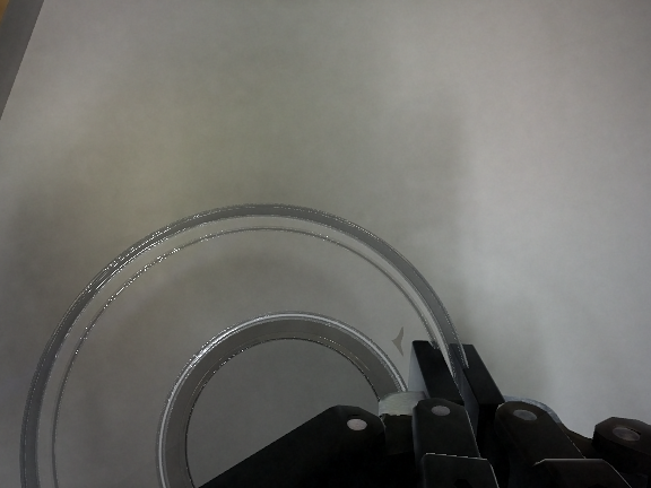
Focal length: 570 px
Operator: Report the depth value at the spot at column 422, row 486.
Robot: 97 mm.
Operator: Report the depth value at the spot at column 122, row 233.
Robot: 269 mm.
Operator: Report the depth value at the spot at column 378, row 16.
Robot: 313 mm.
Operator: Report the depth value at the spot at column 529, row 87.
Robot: 280 mm.
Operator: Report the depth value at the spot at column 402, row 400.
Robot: 135 mm.
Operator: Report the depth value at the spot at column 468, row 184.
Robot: 260 mm.
